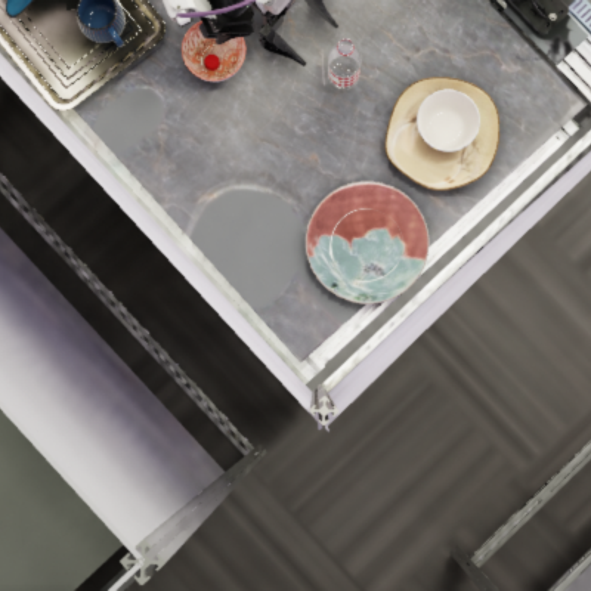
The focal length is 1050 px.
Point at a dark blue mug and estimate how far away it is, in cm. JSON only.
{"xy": [102, 27], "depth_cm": 187.2}
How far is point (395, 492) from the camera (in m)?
2.793
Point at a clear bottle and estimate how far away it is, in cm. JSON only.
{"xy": [346, 62], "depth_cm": 180.6}
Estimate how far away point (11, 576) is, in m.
1.846
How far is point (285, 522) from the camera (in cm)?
277.9
